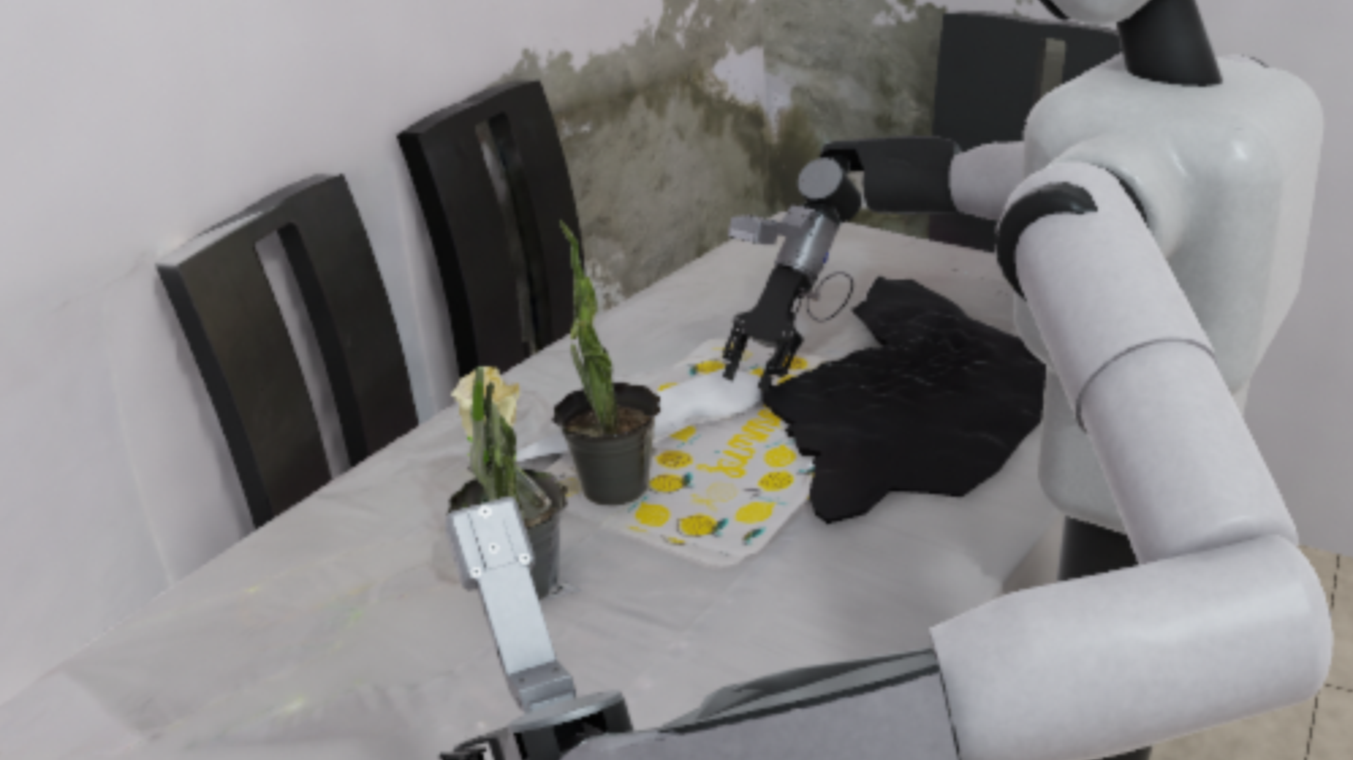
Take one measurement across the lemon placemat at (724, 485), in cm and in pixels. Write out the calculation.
Physical span ≈ 24.5 cm
Endpoints: (607, 518), (812, 461)
Span in the image = sqrt((812 - 607)^2 + (518 - 461)^2) = 213 px
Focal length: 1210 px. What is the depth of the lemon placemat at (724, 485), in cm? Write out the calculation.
Depth = focal length * physical span / span in the image = 1210 * 24.5 / 213 = 139.2 cm
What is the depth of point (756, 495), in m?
1.33
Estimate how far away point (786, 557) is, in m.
1.24
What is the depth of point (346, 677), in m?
1.10
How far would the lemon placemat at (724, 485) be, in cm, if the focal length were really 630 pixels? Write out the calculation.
Depth = focal length * physical span / span in the image = 630 * 24.5 / 213 = 72.5 cm
